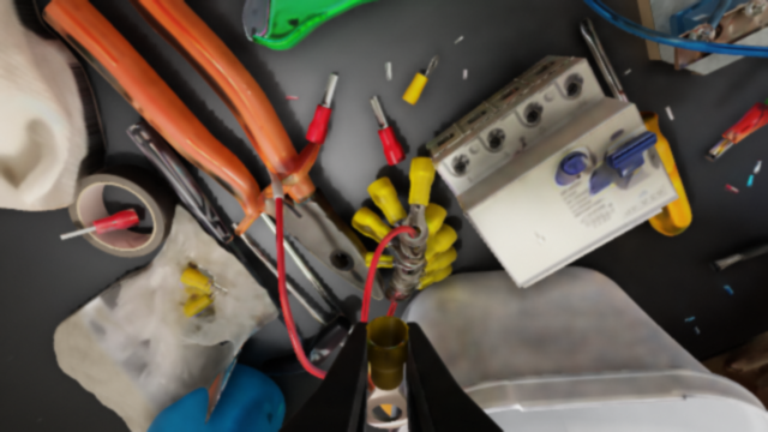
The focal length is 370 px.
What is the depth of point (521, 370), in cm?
16.7
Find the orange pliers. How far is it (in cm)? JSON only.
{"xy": [207, 59], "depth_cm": 17.5}
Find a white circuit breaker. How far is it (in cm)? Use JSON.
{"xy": [545, 190], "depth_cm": 15.1}
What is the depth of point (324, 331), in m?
0.243
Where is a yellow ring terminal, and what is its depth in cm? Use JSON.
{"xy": [383, 333], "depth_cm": 10.5}
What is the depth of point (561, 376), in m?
0.156
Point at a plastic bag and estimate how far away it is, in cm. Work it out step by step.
Pixel: (202, 286)
Edges: (117, 281), (225, 386)
Span in pixels = √((225 − 117)² + (386 − 281)²) = 151 px
True span ≈ 9.8 cm
Distance = focal length × true span ÷ span in pixels = 370 × 9.8 ÷ 151 = 24.0 cm
